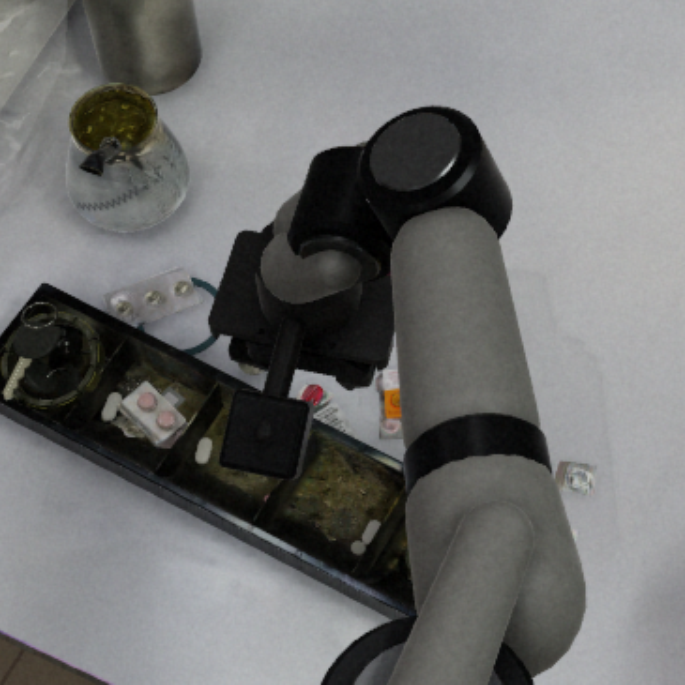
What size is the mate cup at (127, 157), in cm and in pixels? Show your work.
Real size ≈ 9.8 cm
Edges: (127, 84), (127, 230)
Size in pixels = 230 − 84 = 146 px
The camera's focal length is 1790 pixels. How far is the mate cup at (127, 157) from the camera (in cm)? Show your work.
Depth = focal length × real size ÷ size in pixels = 1790 × 9.8 ÷ 146 = 120.2 cm
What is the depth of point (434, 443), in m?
0.763
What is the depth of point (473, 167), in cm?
85.3
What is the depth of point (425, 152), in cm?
85.8
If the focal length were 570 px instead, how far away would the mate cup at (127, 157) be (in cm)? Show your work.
Depth = focal length × real size ÷ size in pixels = 570 × 9.8 ÷ 146 = 38.3 cm
